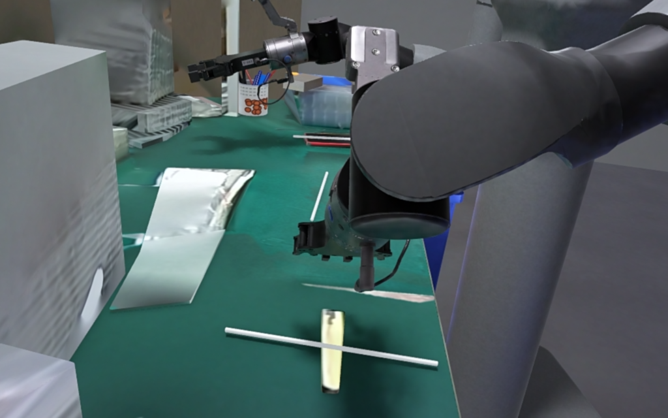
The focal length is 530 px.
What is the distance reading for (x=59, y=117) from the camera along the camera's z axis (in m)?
0.445

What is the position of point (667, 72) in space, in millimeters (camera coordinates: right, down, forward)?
(183, -75, 291)

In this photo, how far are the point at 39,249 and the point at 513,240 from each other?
0.697 m

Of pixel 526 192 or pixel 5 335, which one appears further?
pixel 526 192

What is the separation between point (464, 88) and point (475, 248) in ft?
2.354

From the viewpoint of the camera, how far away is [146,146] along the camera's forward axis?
1.072m

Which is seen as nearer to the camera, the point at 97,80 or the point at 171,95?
the point at 97,80

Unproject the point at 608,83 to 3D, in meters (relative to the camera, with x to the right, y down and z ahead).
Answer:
(0.146, -0.067, 0.282)

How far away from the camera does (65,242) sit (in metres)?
0.472

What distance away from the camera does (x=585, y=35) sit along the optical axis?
2.347 feet

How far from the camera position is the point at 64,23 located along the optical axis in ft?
3.612

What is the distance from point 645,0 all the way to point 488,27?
35.4 centimetres

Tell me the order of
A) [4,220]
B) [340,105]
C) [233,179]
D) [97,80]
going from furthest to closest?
[340,105]
[233,179]
[97,80]
[4,220]

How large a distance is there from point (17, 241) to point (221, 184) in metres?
0.527

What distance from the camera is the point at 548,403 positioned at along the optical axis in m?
1.164

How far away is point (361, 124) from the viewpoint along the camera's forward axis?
256mm

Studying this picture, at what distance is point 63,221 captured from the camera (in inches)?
18.32
